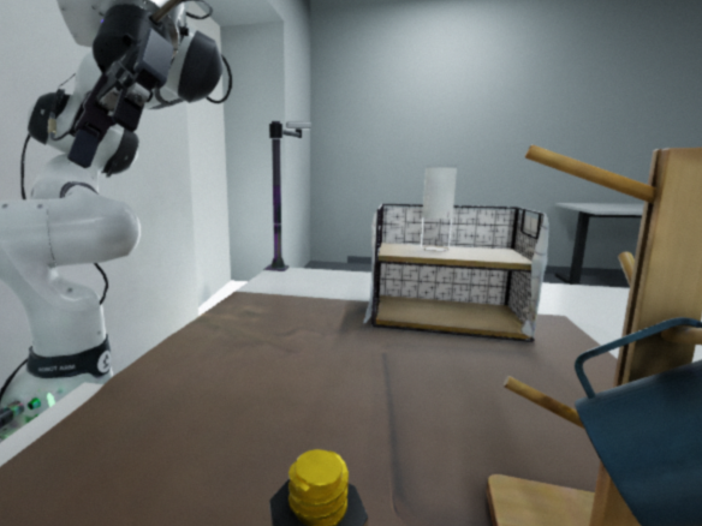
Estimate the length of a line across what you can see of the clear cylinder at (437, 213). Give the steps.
Physical size ≈ 18.1 cm
Edges: (434, 252), (441, 164)
Apparent size = √((441 - 434)² + (252 - 164)²) = 88 px
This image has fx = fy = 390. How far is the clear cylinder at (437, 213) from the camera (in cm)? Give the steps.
Depth = focal length × physical size / apparent size = 390 × 18.1 / 88 = 80.2 cm
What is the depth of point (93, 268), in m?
1.32
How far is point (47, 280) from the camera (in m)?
0.62
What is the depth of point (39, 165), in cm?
110.5
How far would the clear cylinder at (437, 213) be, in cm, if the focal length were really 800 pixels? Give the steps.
Depth = focal length × physical size / apparent size = 800 × 18.1 / 88 = 164.5 cm
